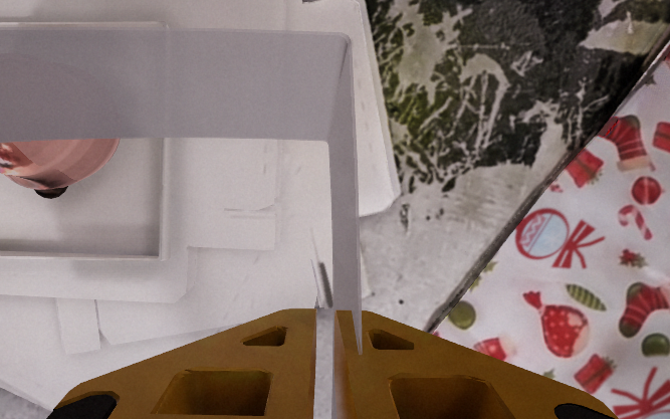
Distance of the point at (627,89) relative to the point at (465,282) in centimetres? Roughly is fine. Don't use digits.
Eleven centimetres
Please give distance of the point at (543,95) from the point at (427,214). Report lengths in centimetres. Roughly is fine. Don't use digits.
Eight centimetres
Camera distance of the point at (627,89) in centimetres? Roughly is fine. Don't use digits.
Thirty centimetres
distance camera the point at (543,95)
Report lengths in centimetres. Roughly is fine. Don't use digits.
Thirty centimetres
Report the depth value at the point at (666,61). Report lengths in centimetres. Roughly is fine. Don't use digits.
Twenty-nine centimetres
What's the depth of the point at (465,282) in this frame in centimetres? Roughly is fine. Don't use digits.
Thirty centimetres
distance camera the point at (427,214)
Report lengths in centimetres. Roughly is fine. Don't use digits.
Thirty centimetres
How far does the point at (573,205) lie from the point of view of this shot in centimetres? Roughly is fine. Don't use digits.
Twenty-nine centimetres
